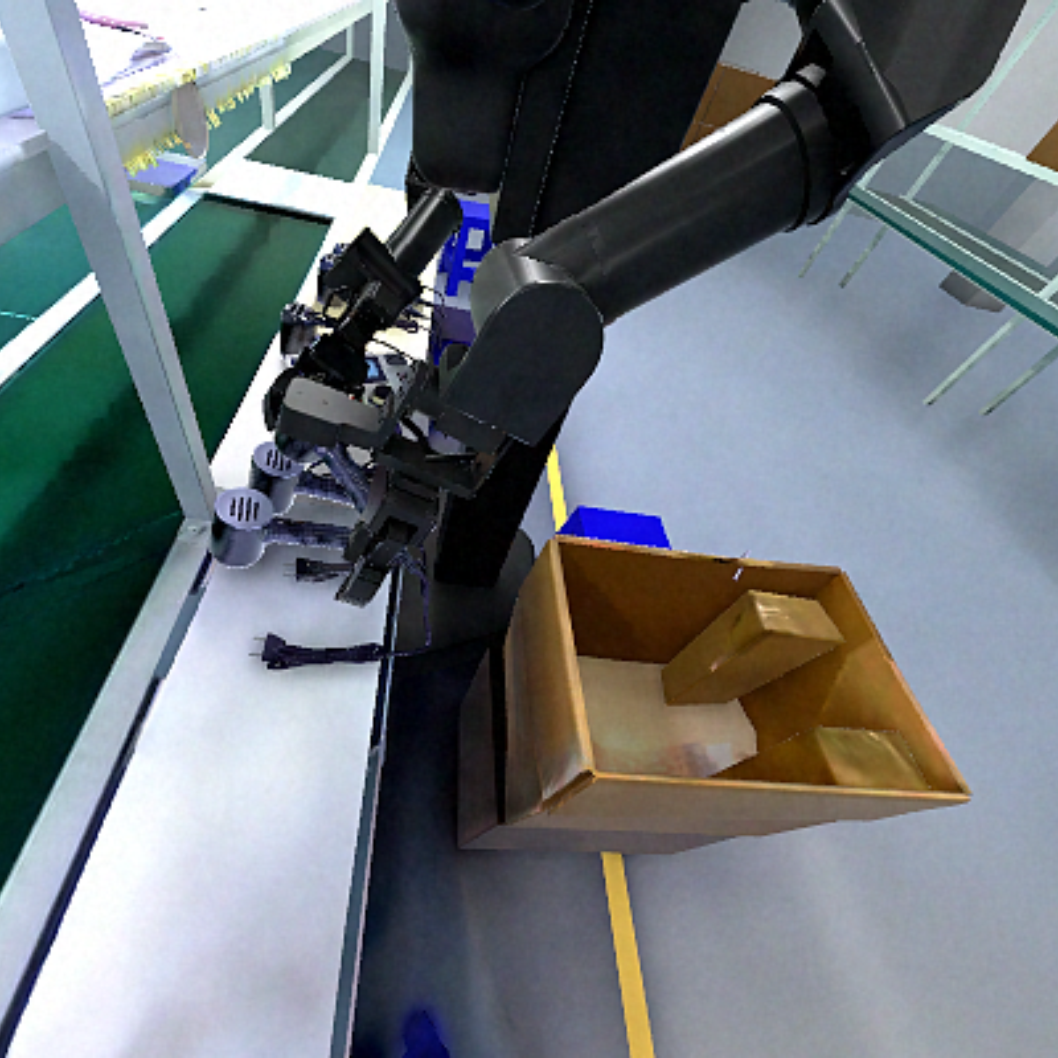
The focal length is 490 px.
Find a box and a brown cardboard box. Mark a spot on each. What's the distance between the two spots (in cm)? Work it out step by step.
Box: pixel (794, 630), depth ≈ 80.5 cm
Brown cardboard box: pixel (641, 763), depth ≈ 95.0 cm
Difference across the image ≈ 35.1 cm
Depth difference = 95.0 - 80.5 = 14.5 cm
Straight-line distance = √(difference across the image² + depth difference²) = √(35.1² + 14.5²) = 38.0 cm
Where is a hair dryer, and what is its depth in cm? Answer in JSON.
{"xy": [244, 546], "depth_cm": 63.3}
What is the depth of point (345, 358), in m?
0.69
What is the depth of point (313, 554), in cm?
72.5
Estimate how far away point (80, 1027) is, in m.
0.40
